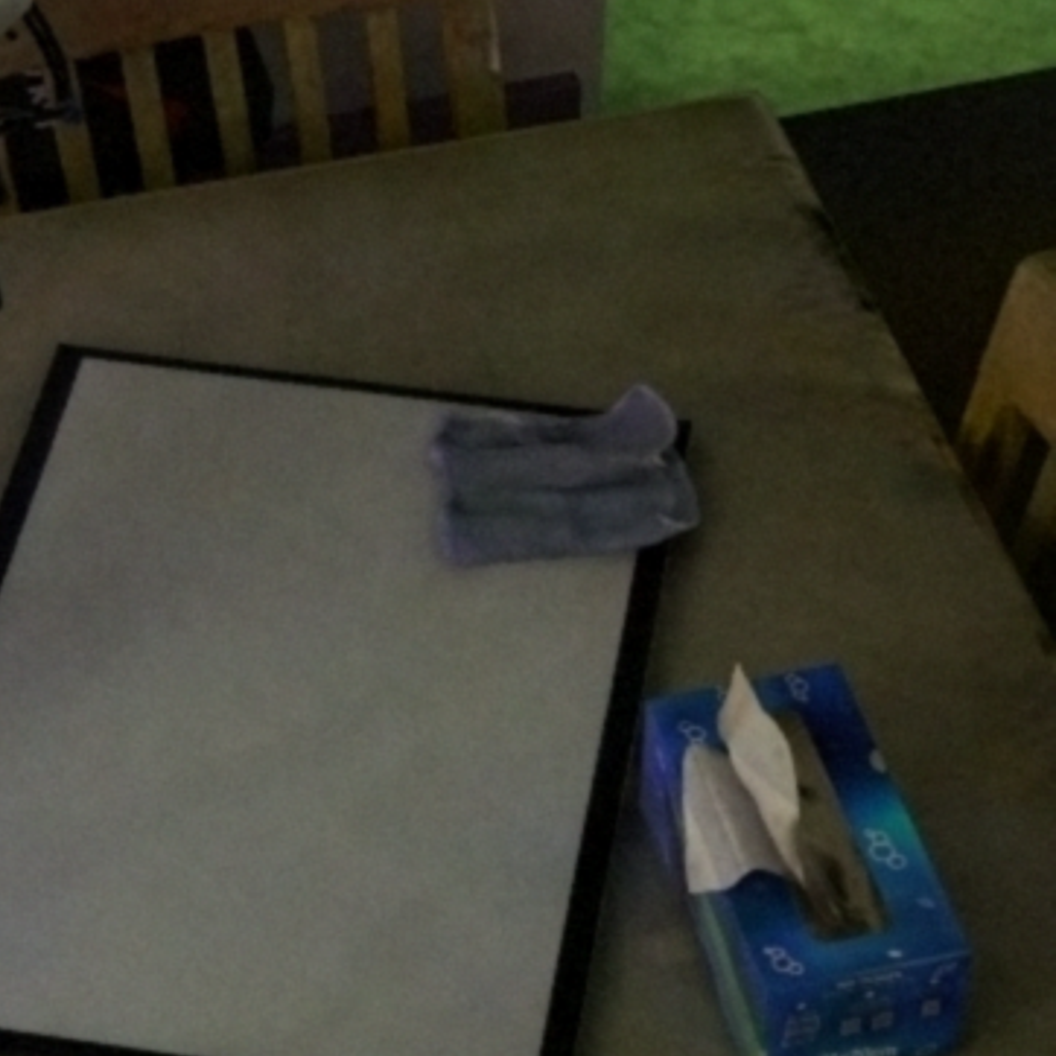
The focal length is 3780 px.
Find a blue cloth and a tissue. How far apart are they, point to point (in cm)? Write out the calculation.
Blue cloth: pixel (587, 471), depth ~ 244.6 cm
Tissue: pixel (721, 789), depth ~ 214.9 cm
Offset across the image ~ 19.5 cm
Depth offset = 244.6 - 214.9 = 29.7 cm
Distance = sqrt(offset across the image**2 + depth offset**2) = sqrt(19.5**2 + 29.7**2) = 35.5 cm
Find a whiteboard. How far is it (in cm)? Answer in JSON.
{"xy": [377, 751], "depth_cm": 229.7}
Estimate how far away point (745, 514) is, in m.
2.456
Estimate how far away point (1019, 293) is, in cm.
244.9
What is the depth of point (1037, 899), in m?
2.224
